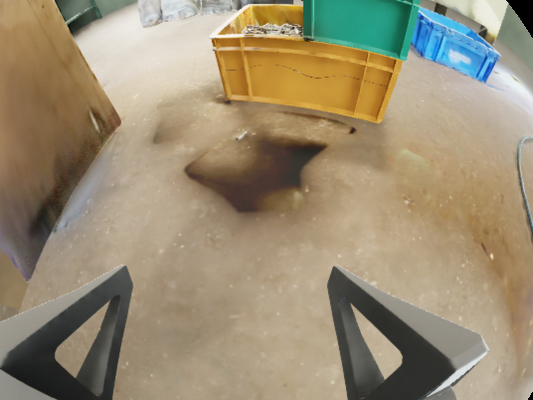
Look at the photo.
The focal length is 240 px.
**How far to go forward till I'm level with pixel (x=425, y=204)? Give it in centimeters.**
23.8 cm from the fingertips.

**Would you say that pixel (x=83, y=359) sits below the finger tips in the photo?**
Yes.

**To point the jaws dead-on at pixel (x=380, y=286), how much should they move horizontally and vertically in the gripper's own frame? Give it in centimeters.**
You'd move 22.8 cm right and 17.0 cm down.

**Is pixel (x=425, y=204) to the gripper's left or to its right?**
The answer is right.

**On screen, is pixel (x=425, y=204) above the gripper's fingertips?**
Yes.

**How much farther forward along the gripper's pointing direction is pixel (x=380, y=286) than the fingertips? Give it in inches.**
Pixel (x=380, y=286): 5.4 in.

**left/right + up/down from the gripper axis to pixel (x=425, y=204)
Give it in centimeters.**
You'd move 36.7 cm right and 7.6 cm down.

